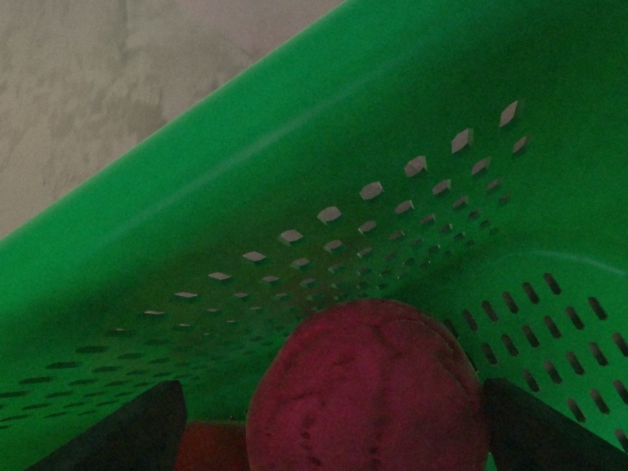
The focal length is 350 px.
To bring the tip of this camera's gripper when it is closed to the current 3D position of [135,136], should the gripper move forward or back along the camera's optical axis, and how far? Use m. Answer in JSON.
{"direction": "forward", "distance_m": 0.088}

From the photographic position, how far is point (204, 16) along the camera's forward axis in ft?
0.579

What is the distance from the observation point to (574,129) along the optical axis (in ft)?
0.201

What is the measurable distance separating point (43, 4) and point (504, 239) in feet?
0.933

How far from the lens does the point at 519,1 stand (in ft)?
0.114

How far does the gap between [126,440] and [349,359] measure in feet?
0.153

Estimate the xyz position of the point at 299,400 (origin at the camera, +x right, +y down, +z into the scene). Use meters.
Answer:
(-0.003, 0.036, 0.078)

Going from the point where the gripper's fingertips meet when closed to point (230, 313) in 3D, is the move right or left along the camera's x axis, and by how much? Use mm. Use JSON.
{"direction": "left", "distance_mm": 24}

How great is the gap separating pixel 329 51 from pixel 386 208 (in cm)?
3.1

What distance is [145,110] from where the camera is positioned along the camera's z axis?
7.08 inches

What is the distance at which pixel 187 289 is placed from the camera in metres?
0.060

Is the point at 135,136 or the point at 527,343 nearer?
the point at 527,343

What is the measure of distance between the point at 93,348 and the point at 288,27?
0.499 feet

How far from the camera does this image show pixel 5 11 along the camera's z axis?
225mm

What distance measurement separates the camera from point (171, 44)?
180mm

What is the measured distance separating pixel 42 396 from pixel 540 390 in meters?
0.137

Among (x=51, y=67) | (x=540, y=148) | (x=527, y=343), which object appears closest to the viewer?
(x=540, y=148)

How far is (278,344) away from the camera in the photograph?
0.425 ft

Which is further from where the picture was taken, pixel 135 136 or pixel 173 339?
pixel 135 136

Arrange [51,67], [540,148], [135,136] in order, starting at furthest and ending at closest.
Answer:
[51,67] → [135,136] → [540,148]

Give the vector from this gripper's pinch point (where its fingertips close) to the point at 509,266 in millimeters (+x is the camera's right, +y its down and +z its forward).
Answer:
(60, -32, 27)

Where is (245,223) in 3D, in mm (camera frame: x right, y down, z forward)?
(-9, -2, 49)

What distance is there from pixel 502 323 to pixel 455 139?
68 millimetres

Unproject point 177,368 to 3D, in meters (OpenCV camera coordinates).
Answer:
(-0.040, 0.039, 0.104)

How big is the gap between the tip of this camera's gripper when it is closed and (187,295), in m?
0.093

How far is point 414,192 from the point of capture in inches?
2.38
